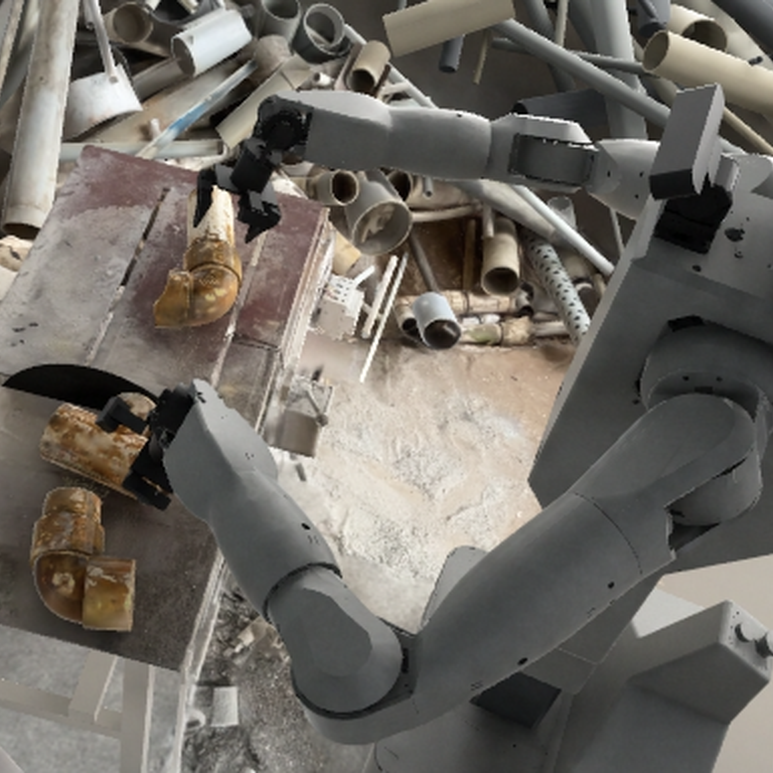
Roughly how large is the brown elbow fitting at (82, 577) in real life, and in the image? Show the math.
Real span ≈ 18.8 cm
Edge pixels: (82, 489), (82, 627)
Span in pixels = 627 − 489 = 138 px
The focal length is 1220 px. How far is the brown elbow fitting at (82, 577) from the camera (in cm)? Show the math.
Distance = focal length × real span ÷ span in pixels = 1220 × 18.8 ÷ 138 = 166.2 cm
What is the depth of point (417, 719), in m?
1.186
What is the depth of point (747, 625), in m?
1.799
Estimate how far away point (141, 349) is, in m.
1.914
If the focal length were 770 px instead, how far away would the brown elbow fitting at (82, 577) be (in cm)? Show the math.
Distance = focal length × real span ÷ span in pixels = 770 × 18.8 ÷ 138 = 104.9 cm
